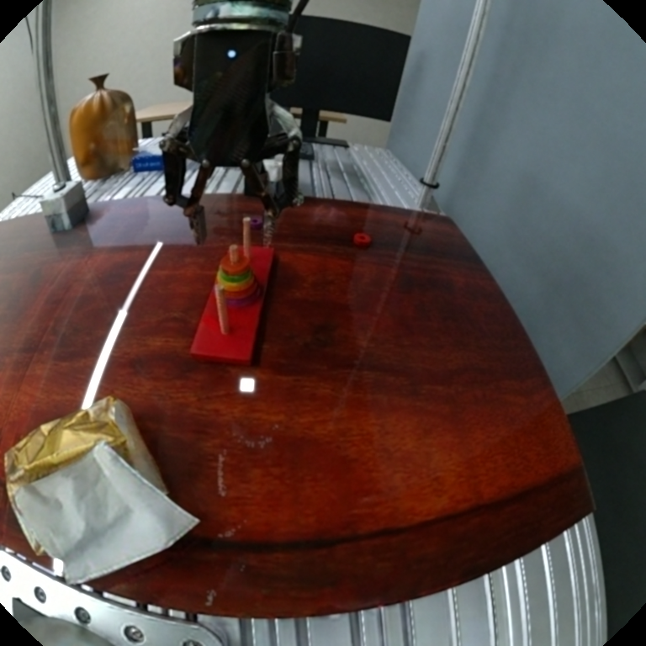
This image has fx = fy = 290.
Query: Tell me if the surface at (160, 355) is farther away than the amber plastic bag near (96, 128).
Result: No
Query: How much more depth does the grey push button box near (67, 211) have than the orange hanoi block near (236, 272)? Tell me briefly.
Result: The gap is 7.6 cm.
Query: Is the gap between the camera and the surface at (230, 479) smaller than 50 cm?
Result: Yes
Query: For this image, is the surface at (127, 186) less than 90 cm away from the camera?
Result: Yes
Query: Let me know the depth of the surface at (209, 275). Tell me briefly.
Result: It's about 34.9 cm away.
Query: distance camera the surface at (622, 471)
Tell me briefly.
Result: The depth is 27.5 cm.
